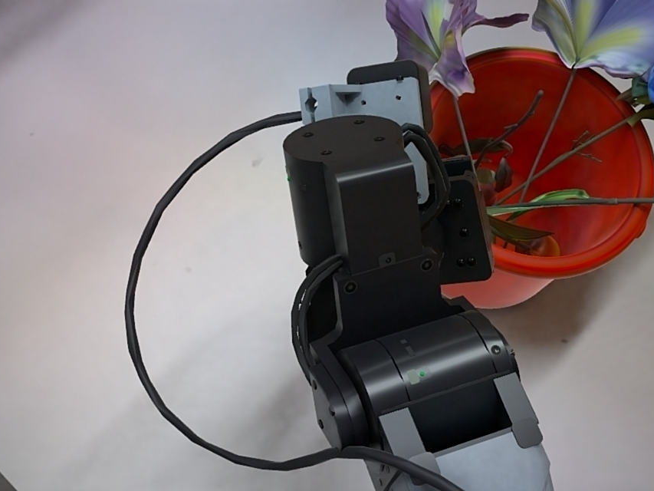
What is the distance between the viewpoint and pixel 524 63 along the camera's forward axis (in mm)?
831

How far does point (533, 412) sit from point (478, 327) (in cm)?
4.4

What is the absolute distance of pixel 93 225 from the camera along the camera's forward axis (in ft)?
2.935

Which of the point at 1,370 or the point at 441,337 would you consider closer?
the point at 441,337

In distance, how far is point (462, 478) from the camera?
1.368 ft

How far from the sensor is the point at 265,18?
3.281 feet

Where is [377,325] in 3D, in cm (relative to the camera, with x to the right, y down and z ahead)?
(2.4, 3.7, 47.7)

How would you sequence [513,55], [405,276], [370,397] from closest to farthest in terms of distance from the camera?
[370,397] → [405,276] → [513,55]

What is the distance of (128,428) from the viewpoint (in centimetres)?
83.1

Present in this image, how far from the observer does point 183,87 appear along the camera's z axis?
959 millimetres

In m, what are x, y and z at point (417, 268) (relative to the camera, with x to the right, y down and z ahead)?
(0.042, 0.011, 0.472)

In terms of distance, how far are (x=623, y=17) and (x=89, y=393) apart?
52.0 cm

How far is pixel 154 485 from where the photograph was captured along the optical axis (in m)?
0.817

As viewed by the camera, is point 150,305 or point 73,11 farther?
point 73,11

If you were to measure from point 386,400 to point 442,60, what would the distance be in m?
0.395

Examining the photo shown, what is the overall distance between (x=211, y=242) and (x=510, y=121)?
285 millimetres

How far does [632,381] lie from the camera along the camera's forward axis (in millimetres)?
904
